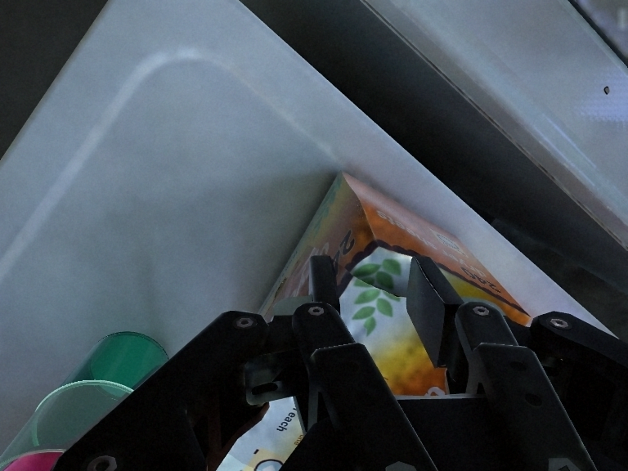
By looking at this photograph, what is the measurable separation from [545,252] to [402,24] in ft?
3.025

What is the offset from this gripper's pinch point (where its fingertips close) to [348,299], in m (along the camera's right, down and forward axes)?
(-0.003, 0.015, 0.059)

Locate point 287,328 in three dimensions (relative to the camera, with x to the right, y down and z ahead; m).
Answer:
(-0.007, 0.024, 0.125)

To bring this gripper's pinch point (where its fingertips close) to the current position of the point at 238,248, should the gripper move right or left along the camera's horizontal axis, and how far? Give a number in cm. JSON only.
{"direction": "left", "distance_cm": 7.7}

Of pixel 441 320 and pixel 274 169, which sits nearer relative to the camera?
pixel 441 320

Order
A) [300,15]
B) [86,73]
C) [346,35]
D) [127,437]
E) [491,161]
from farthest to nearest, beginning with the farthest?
[300,15], [491,161], [346,35], [86,73], [127,437]

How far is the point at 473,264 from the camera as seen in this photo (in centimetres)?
30.3

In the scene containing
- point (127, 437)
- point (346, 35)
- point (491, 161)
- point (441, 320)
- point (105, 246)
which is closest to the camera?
point (127, 437)

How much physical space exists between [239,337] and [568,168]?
0.340 m

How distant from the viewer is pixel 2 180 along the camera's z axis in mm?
325

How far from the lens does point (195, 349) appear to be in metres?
0.105

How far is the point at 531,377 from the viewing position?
9.4cm

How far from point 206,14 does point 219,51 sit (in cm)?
2.3

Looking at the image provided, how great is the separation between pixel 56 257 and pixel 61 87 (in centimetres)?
12.2

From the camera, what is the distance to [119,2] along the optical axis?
0.982 feet

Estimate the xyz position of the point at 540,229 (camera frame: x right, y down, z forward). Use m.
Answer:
(0.342, -0.009, 0.720)

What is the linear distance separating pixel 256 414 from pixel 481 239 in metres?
0.298

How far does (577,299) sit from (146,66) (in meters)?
0.930

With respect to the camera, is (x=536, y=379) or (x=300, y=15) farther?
(x=300, y=15)

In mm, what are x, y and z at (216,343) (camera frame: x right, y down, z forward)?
(-22, 25, 108)

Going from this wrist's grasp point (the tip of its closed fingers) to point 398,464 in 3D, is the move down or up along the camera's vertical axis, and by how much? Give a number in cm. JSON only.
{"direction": "down", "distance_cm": 1.9}

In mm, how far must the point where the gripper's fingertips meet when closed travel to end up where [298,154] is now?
191

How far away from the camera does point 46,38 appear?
1109mm

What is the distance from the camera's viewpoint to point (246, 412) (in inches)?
4.71

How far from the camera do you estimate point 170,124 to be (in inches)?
12.97

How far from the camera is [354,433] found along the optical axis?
0.260 ft

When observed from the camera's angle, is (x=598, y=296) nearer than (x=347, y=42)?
No
